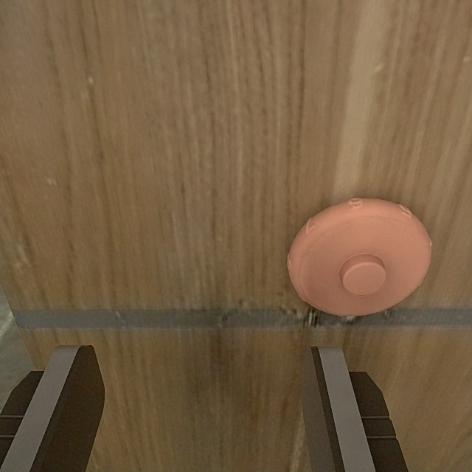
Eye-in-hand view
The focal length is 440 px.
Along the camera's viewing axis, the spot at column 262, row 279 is two hundred ninety-one millimetres out.
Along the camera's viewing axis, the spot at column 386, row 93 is two hundred twenty millimetres out.
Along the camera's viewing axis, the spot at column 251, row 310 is three hundred eight millimetres out.
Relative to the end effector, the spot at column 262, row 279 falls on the right.
